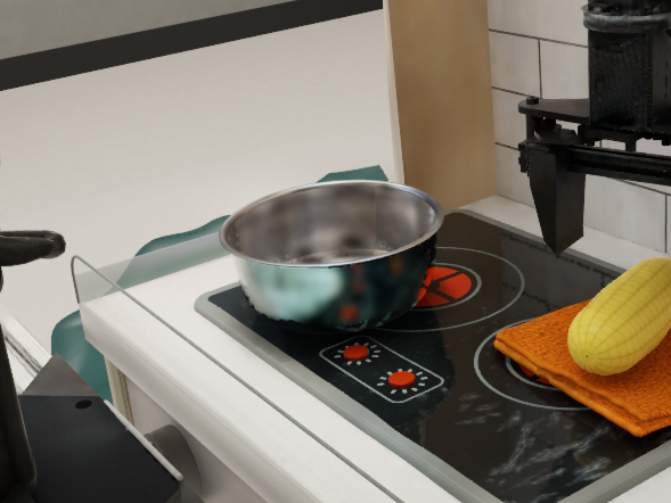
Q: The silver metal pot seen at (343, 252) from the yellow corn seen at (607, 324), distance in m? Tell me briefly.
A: About 0.205 metres, straight-line.
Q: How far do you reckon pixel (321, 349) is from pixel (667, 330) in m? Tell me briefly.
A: Around 0.163 metres.
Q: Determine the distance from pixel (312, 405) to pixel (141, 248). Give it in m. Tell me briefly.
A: About 1.696 metres, straight-line.
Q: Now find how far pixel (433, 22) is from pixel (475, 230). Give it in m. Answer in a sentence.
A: I'd say 0.128 metres.
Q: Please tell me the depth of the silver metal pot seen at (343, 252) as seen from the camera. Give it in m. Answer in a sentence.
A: I'd say 0.624 metres.
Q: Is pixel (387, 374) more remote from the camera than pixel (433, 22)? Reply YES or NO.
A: NO
